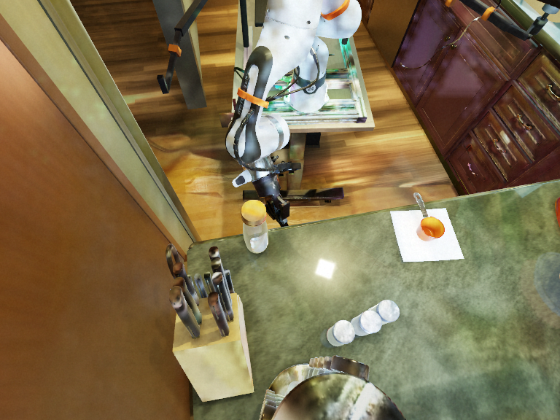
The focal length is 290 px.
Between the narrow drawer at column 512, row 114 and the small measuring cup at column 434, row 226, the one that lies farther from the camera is the narrow drawer.
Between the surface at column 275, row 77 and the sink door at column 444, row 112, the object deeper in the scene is the sink door at column 444, row 112.
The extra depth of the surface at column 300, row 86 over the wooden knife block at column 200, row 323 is sixty centimetres.
